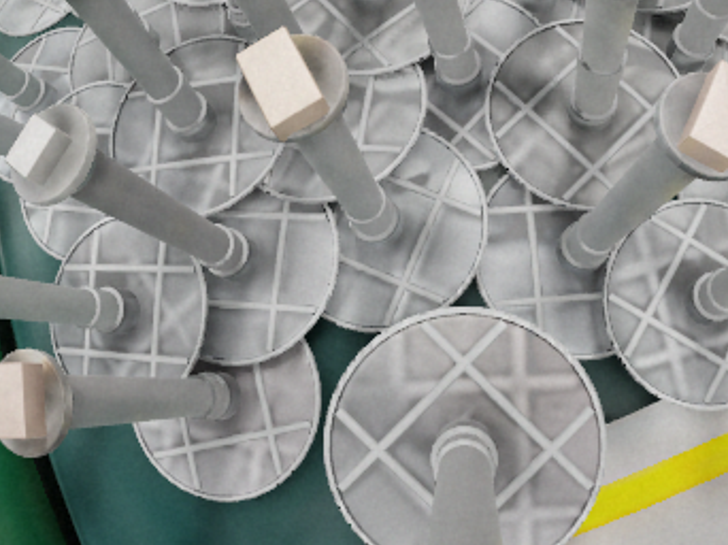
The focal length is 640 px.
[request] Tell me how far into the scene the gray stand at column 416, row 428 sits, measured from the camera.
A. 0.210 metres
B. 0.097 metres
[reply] A.
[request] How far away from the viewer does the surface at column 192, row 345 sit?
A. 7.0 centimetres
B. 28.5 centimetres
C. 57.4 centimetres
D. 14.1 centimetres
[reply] B.
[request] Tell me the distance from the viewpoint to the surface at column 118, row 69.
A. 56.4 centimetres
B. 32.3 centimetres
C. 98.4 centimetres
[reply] B.
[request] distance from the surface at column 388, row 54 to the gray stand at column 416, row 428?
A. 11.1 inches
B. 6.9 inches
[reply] B.
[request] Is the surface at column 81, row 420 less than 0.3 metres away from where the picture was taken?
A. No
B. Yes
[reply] B.
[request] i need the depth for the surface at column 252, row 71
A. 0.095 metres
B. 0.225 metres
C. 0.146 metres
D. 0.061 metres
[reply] C.
